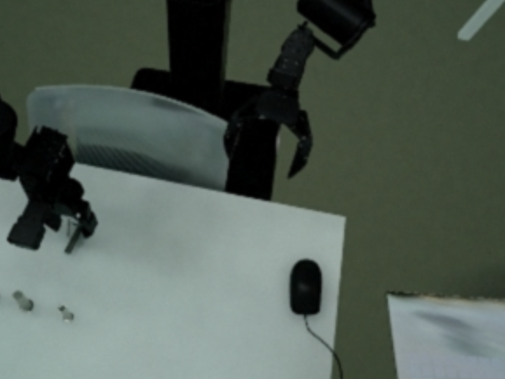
The actual length of the black computer mouse at column 303, row 269 is close to 4 in.
The camera sees the black computer mouse at column 303, row 269 at a depth of 42 in.
